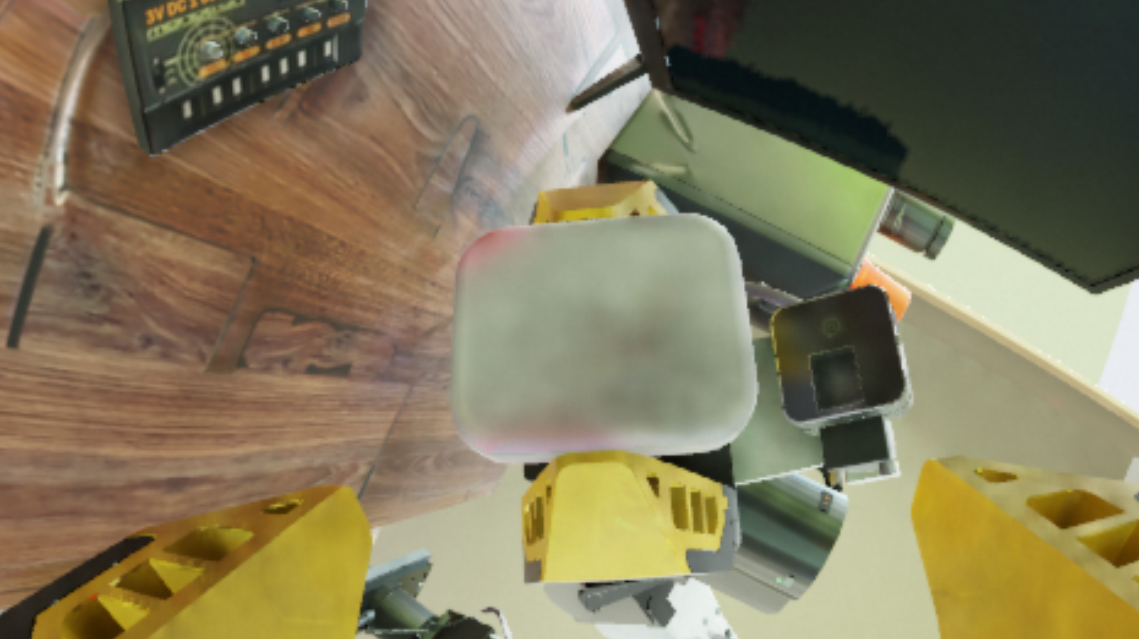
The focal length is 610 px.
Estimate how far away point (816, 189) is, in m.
0.560
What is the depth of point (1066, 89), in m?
0.245
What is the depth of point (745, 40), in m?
0.375
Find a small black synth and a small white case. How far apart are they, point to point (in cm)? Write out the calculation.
Small black synth: pixel (285, 23), depth ≈ 19.4 cm
Small white case: pixel (628, 321), depth ≈ 12.6 cm
Offset in the image plane ≈ 18.0 cm
Depth offset = 19.4 - 12.6 = 6.8 cm
Total distance = √(offset in the image plane² + depth offset²) = √(18.0² + 6.8²) = 19.2 cm
